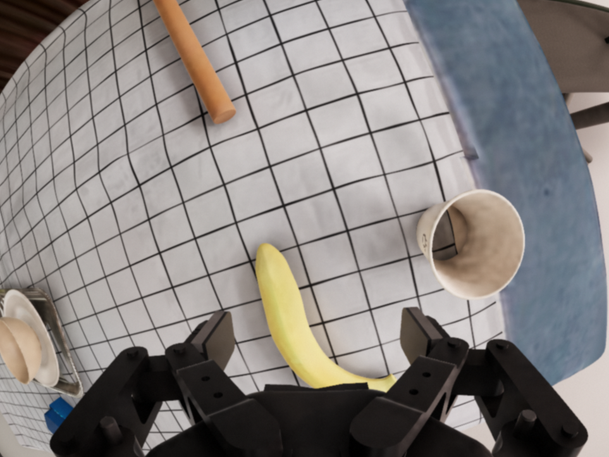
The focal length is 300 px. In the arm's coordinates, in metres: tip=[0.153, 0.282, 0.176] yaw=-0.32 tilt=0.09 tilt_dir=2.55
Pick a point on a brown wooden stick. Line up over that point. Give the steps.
Brown wooden stick: pixel (162, 0)
Spot straight below the gripper: (328, 267)
Gap right in the image ≈ -0.169 m
Gap up in the image ≈ 0.294 m
Image right, in the arm's axes = (cos(yaw), sin(yaw)) = (cos(-0.32), sin(-0.32)) = (0.949, -0.315)
Image up, in the arm's axes = (-sin(yaw), cos(yaw)) = (0.315, 0.949)
Move = gap right * image right + gap up * image up = -0.169 * (0.949, -0.315) + 0.294 * (0.315, 0.949) = (-0.068, 0.332) m
Goal = tip + move = (0.153, 0.282) + (-0.068, 0.332) = (0.085, 0.614) m
Length of the move = sqrt((-0.068)^2 + 0.332^2) = 0.339 m
Lined up before the move (within 0.02 m)? 0.339 >= 0.02, so no
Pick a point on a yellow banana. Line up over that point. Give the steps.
Yellow banana: pixel (298, 347)
Spot straight below the gripper: (328, 267)
Gap right in the image ≈ -0.025 m
Gap up in the image ≈ -0.066 m
Image right, in the arm's axes = (cos(yaw), sin(yaw)) = (cos(-0.32), sin(-0.32)) = (0.949, -0.315)
Image up, in the arm's axes = (-sin(yaw), cos(yaw)) = (0.315, 0.949)
Move = gap right * image right + gap up * image up = -0.025 * (0.949, -0.315) + (-0.066) * (0.315, 0.949) = (-0.045, -0.055) m
Goal = tip + move = (0.153, 0.282) + (-0.045, -0.055) = (0.108, 0.227) m
Length of the move = sqrt((-0.045)^2 + (-0.055)^2) = 0.071 m
Lined up before the move (within 0.02 m)? 0.071 >= 0.02, so no
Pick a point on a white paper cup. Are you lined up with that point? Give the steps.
White paper cup: pixel (496, 252)
Spot straight below the gripper: (328, 267)
Gap right in the image ≈ 0.136 m
Gap up in the image ≈ 0.023 m
Image right, in the arm's axes = (cos(yaw), sin(yaw)) = (cos(-0.32), sin(-0.32)) = (0.949, -0.315)
Image up, in the arm's axes = (-sin(yaw), cos(yaw)) = (0.315, 0.949)
Move = gap right * image right + gap up * image up = 0.136 * (0.949, -0.315) + 0.023 * (0.315, 0.949) = (0.136, -0.021) m
Goal = tip + move = (0.153, 0.282) + (0.136, -0.021) = (0.289, 0.261) m
Length of the move = sqrt(0.136^2 + (-0.021)^2) = 0.138 m
Lined up (within 0.02 m)? 0.138 >= 0.02, so no
